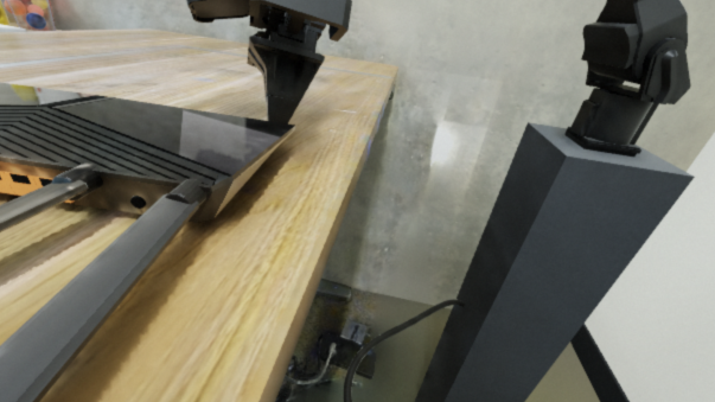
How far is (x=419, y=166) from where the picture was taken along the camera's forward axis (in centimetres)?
100.0

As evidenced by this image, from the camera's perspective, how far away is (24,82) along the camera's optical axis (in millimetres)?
348

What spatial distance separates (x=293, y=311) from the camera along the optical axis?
12.9 centimetres

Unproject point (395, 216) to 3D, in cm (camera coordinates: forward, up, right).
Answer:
(110.3, -5.4, 13.5)

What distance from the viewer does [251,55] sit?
27.6cm

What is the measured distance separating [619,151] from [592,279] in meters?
0.179

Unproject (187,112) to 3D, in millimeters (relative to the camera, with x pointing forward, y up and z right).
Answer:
(234, 66, -127)

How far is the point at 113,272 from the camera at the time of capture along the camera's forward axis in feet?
0.335

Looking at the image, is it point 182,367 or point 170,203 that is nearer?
point 182,367

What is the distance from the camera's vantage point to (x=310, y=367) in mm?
995

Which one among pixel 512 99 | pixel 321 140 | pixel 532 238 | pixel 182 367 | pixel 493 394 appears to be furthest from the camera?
pixel 512 99

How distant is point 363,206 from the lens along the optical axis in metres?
1.107

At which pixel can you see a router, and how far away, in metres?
[59,151], 0.158 metres

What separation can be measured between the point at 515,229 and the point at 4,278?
498mm

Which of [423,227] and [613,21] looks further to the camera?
[423,227]

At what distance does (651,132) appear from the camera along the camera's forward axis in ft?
2.761

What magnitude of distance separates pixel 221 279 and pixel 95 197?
0.281ft

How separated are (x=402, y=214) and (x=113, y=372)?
1021mm
